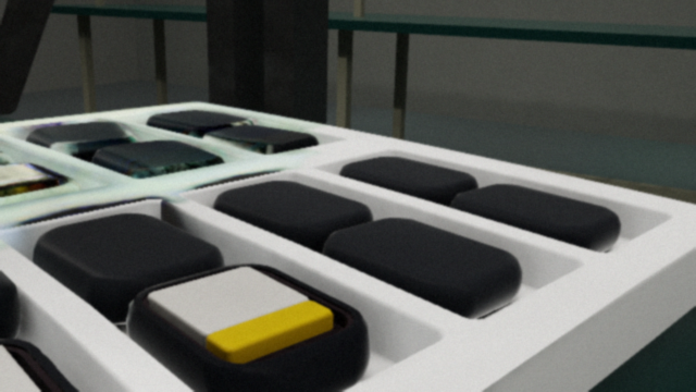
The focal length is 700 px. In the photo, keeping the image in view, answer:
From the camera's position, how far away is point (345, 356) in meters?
0.133

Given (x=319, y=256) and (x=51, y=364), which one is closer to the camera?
(x=51, y=364)

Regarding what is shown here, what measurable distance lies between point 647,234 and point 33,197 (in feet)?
0.607

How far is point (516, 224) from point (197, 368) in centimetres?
11.8

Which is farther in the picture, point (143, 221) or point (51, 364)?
point (143, 221)

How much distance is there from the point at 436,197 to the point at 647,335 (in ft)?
0.281

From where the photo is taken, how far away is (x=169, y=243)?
0.181 metres

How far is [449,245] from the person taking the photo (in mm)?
185

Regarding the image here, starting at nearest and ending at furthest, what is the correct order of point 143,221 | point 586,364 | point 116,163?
point 586,364
point 143,221
point 116,163

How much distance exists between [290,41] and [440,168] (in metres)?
0.608

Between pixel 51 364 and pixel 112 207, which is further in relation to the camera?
pixel 112 207

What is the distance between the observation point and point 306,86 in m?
0.876

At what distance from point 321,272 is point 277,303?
0.021m

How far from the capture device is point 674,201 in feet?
0.760

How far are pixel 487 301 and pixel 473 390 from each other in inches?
2.01

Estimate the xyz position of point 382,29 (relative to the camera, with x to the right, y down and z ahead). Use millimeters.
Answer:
(111, -538, 2258)

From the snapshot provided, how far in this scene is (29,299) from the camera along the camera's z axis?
0.487ft

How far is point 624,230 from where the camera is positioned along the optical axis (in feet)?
0.758

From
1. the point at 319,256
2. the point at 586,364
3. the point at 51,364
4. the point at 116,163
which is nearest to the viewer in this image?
the point at 51,364

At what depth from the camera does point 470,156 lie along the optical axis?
29.0 cm

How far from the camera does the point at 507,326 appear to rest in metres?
0.141

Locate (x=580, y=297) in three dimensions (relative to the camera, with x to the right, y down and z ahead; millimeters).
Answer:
(52, 23, 155)

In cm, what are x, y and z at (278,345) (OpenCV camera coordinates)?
(-1.3, 2.9, 13.5)
